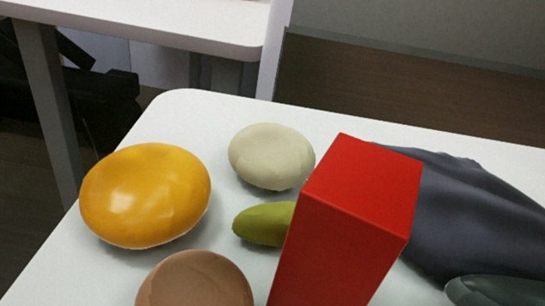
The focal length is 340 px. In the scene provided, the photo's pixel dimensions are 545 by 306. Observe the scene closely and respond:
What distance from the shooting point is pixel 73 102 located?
1224 mm

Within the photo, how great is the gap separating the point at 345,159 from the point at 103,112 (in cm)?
128.0

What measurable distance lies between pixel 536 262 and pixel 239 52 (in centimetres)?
43.7

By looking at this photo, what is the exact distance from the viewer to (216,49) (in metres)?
0.517

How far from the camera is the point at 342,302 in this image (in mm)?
129

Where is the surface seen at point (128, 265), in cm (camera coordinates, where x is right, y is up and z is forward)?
(-7.9, -6.2, 17.8)

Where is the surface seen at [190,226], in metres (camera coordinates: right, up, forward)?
(-0.046, -0.042, 0.188)

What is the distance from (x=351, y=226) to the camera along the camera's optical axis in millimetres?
109

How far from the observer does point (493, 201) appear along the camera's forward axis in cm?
21.2

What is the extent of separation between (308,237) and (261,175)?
4.27 inches

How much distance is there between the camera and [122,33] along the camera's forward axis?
1.692ft

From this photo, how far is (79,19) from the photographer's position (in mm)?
509

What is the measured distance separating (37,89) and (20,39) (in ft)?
0.318

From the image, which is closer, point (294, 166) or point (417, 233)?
point (417, 233)

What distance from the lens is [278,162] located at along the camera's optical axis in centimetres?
22.7

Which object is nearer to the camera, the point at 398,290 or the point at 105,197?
the point at 105,197

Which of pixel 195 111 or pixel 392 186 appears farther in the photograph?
pixel 195 111
